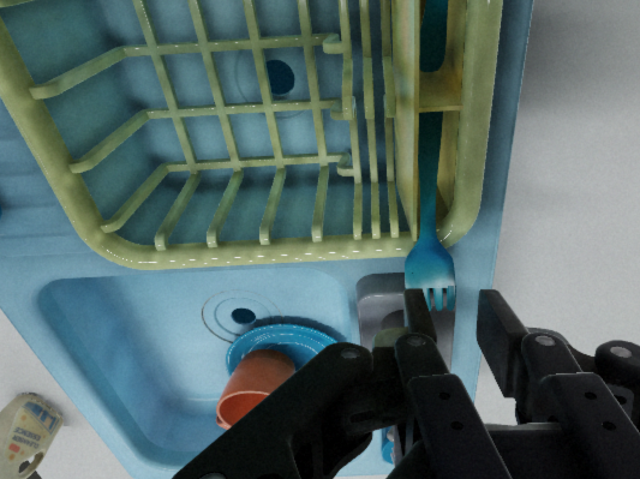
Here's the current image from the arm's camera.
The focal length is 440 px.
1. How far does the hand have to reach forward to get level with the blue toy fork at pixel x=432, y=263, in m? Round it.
0.04 m
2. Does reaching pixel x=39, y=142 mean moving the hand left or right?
left
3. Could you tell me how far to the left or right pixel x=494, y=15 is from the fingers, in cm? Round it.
right 1 cm
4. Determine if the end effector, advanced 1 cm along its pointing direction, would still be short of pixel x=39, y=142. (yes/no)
yes
